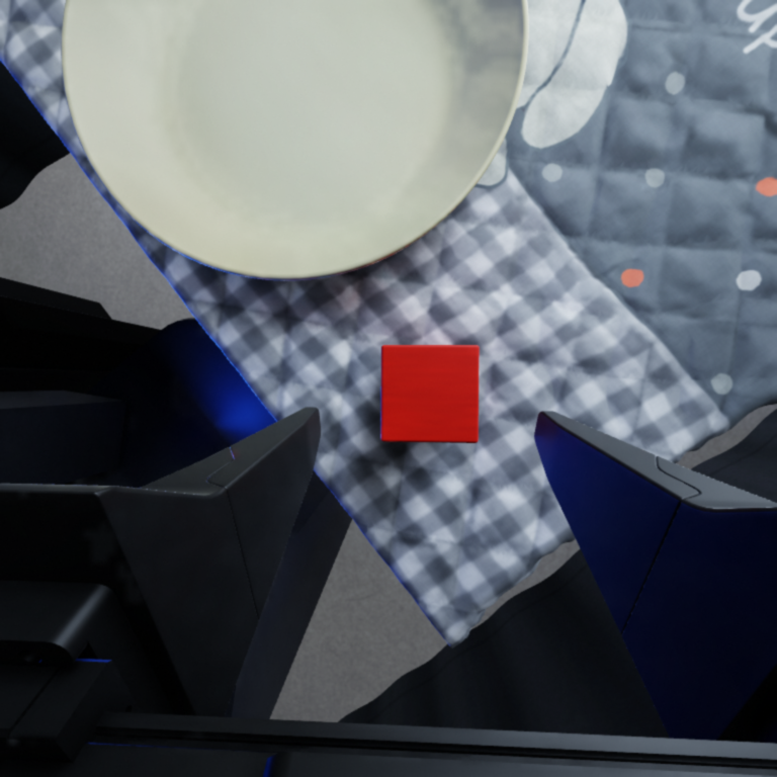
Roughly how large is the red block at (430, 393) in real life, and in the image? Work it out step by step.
True size ≈ 3.1 cm
Endpoints: (381, 393), (478, 394)
Size in the image = √((478 − 381)² + (394 − 393)²) = 97 px
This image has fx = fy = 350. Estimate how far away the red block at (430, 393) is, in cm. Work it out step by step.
Distance = focal length × true size ÷ size in the image = 350 × 3.1 ÷ 97 = 11.2 cm
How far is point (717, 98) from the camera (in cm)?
16.0
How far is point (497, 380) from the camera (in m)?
0.17
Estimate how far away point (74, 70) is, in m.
0.15
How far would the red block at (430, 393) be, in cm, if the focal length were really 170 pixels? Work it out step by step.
Distance = focal length × true size ÷ size in the image = 170 × 3.1 ÷ 97 = 5.4 cm
